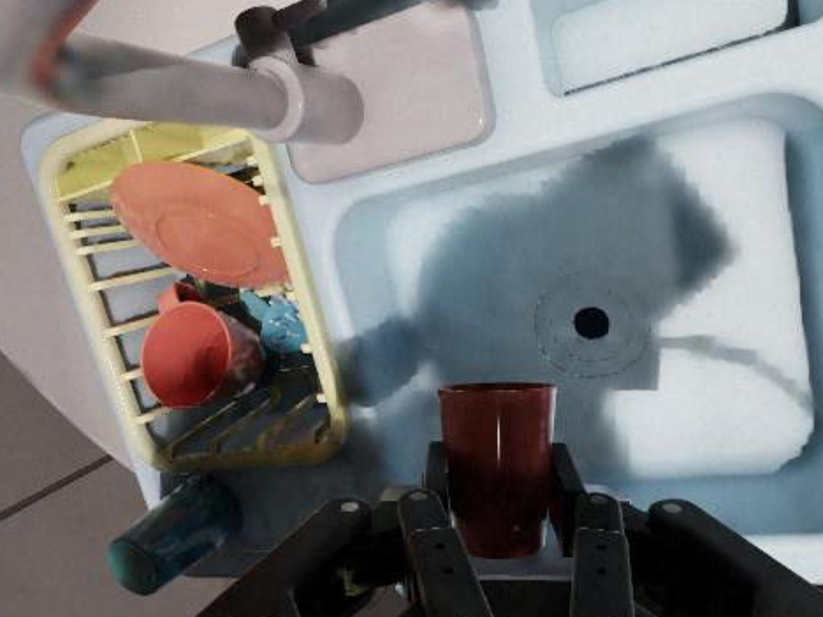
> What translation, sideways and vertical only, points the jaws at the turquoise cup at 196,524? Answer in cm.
14.3 centimeters to the left, then 6.7 centimeters down
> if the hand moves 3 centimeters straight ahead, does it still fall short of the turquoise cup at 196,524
Yes
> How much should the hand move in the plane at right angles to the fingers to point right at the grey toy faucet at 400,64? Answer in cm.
3.4 centimeters to the left, then 13.9 centimeters up
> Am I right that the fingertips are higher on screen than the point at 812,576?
Yes
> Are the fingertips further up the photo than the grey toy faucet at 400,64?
No
